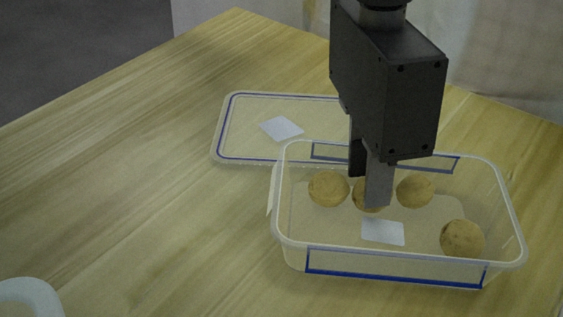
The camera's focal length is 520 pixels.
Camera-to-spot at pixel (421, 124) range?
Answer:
38.6 cm
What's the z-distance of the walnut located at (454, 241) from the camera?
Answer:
46.3 cm
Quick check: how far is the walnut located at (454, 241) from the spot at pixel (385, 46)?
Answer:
19.4 cm
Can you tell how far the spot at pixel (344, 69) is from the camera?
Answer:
46.5 cm
